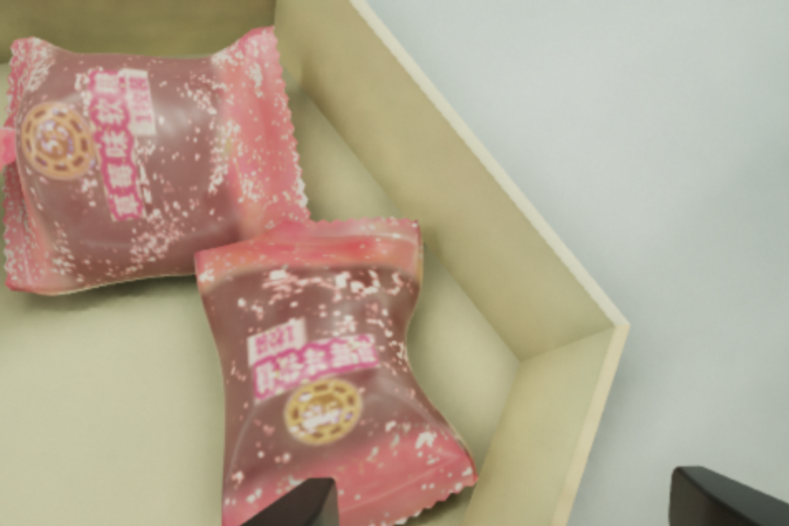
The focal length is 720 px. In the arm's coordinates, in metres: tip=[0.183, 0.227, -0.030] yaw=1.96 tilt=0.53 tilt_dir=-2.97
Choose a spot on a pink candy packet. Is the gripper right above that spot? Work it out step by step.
Pink candy packet: pixel (316, 377)
Where the gripper would land: (452, 503)
Offset right in the image: about -0.030 m
Offset up in the image: about 0.024 m
Image right, in the arm's axes = (cos(yaw), sin(yaw)) = (cos(1.96), sin(1.96)) = (-0.379, 0.925)
Image up, in the arm's axes = (-sin(yaw), cos(yaw)) = (-0.925, -0.379)
Move = offset right * image right + offset up * image up = -0.030 * (-0.379, 0.925) + 0.024 * (-0.925, -0.379) = (-0.011, -0.037) m
Target = tip + move = (0.183, 0.227) + (-0.011, -0.037) = (0.172, 0.190) m
Distance to move = sqrt((-0.011)^2 + (-0.037)^2) = 0.039 m
Lined up (within 0.02 m)? 0.039 >= 0.02, so no
